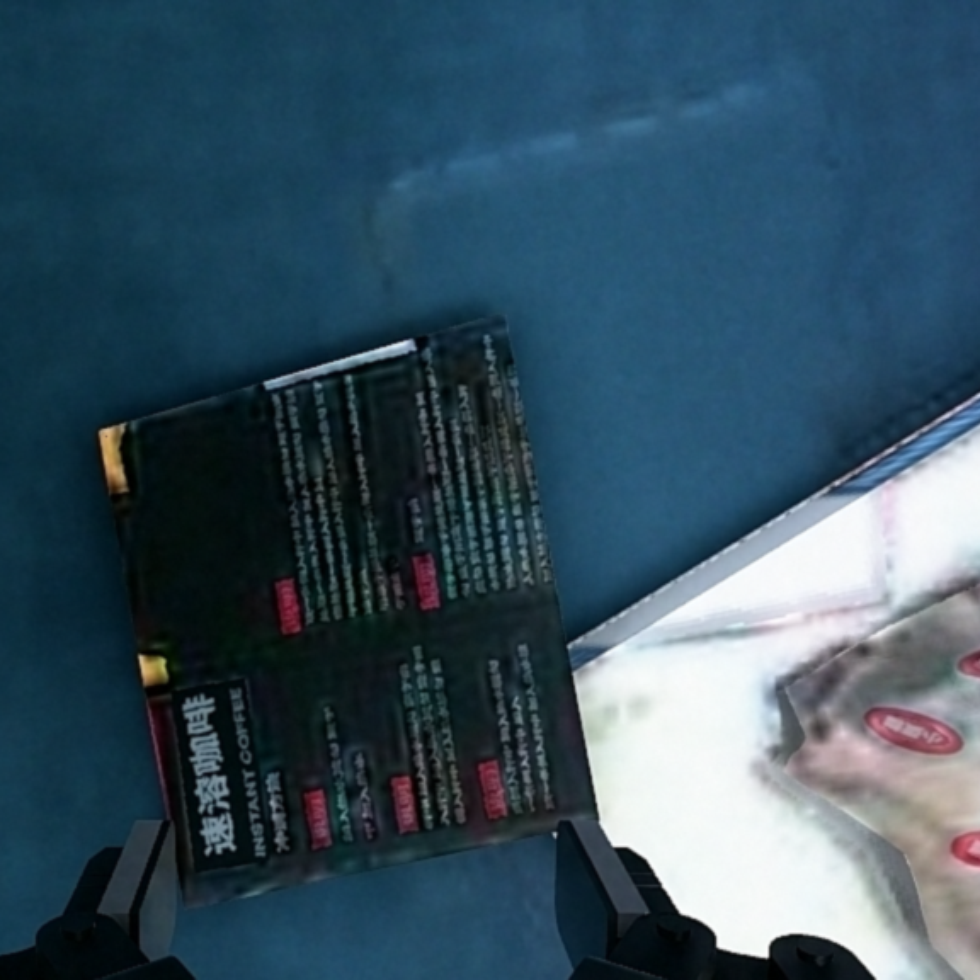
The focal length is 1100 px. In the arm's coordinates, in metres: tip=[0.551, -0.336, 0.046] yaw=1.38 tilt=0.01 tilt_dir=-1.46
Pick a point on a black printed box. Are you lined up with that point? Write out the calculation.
Black printed box: pixel (288, 643)
Spot straight below the gripper: (358, 705)
Gap right in the picture ~ -0.020 m
Gap up in the picture ~ 0.017 m
Picture right, in the arm's axes = (cos(yaw), sin(yaw)) = (cos(1.38), sin(1.38)) = (0.190, 0.982)
Picture up, in the arm's axes = (-sin(yaw), cos(yaw)) = (-0.982, 0.190)
Move = gap right * picture right + gap up * picture up = -0.020 * (0.190, 0.982) + 0.017 * (-0.982, 0.190) = (-0.020, -0.016) m
Target = tip + move = (0.551, -0.336) + (-0.020, -0.016) = (0.531, -0.352) m
Distance to move = sqrt((-0.020)**2 + (-0.016)**2) = 0.026 m
Lined up (within 0.02 m)? 0.026 >= 0.02, so no
